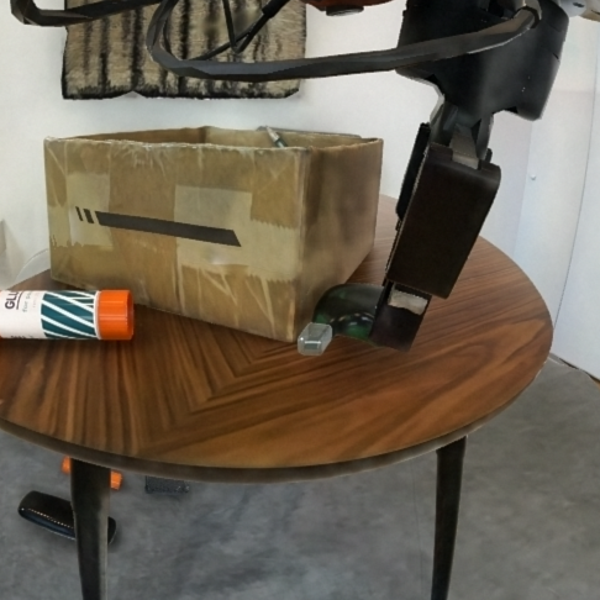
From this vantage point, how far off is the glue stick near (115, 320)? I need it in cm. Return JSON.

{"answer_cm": 22.1}

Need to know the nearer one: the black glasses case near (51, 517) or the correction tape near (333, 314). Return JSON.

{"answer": "correction tape"}

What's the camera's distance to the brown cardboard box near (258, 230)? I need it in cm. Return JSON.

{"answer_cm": 23.0}

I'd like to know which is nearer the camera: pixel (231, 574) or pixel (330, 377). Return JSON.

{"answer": "pixel (330, 377)"}

